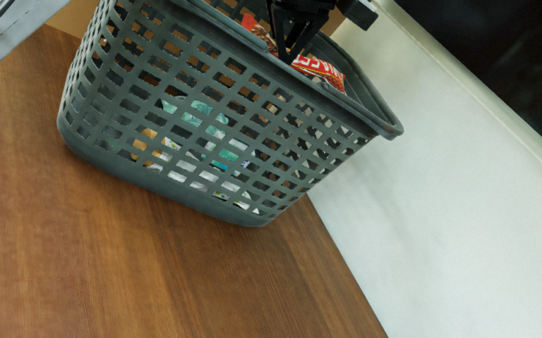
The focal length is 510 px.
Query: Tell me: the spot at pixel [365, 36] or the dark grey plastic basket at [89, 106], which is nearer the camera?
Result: dark grey plastic basket at [89, 106]
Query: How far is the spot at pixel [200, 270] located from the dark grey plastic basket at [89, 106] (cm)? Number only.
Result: 24.8
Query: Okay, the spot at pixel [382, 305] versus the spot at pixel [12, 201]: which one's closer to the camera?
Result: spot at pixel [12, 201]
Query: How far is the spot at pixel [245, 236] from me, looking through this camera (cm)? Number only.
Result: 79.0
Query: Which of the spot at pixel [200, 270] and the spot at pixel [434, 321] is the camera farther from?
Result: spot at pixel [434, 321]
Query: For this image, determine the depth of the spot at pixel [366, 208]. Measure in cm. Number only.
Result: 94.5
